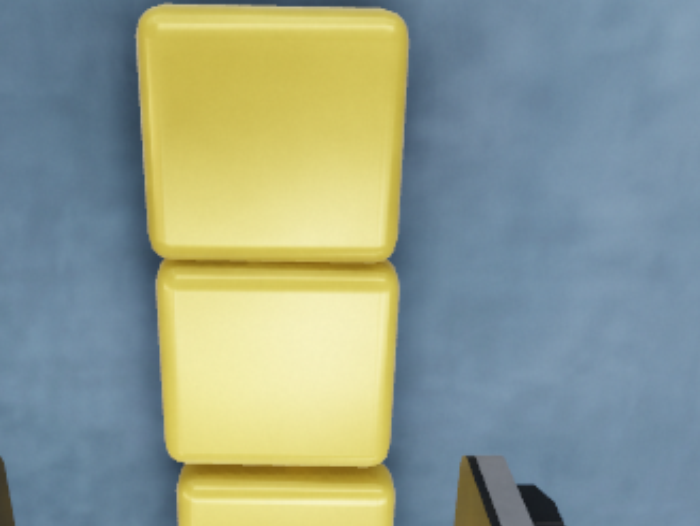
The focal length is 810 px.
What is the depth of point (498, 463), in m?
0.139
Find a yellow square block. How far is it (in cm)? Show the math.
Pixel: (239, 133)
Edges: (143, 133), (403, 133)
Size in pixels = 403 - 143 = 260 px
Real size ≈ 6.5 cm
Depth = focal length * real size / size in pixels = 810 * 6.5 / 260 = 20.2 cm
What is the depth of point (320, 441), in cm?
23.5
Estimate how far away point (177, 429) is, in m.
0.233
